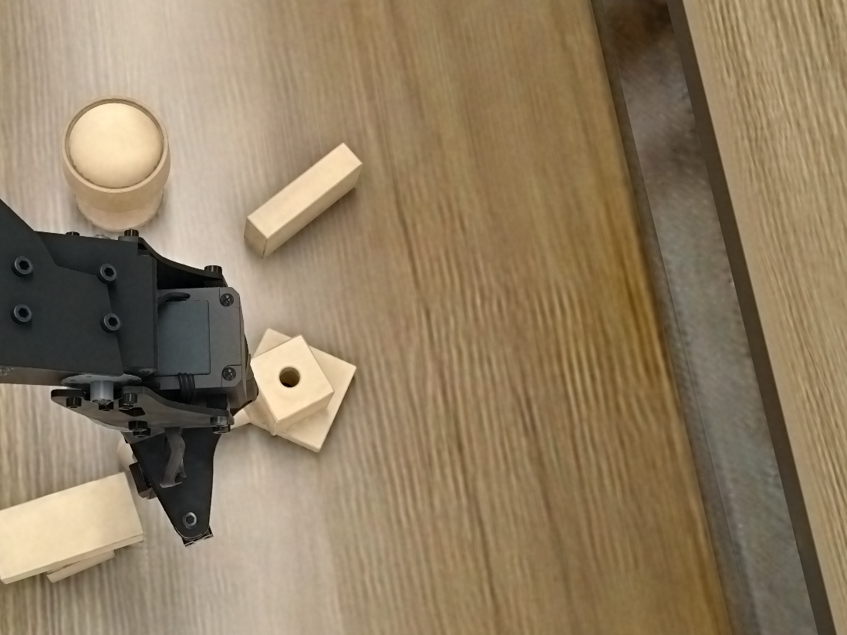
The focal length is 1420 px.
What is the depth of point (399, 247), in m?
0.688
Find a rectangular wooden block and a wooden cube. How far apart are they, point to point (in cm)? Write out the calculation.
Rectangular wooden block: pixel (45, 543), depth ≈ 58.3 cm
Wooden cube: pixel (272, 370), depth ≈ 62.2 cm
Gap across the image ≈ 11.5 cm
Depth gap = 62.2 - 58.3 = 3.9 cm
Total distance = √(gap across the image² + depth gap²) = √(11.5² + 3.9²) = 12.1 cm
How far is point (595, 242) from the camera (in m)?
0.702
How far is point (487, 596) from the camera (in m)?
0.644
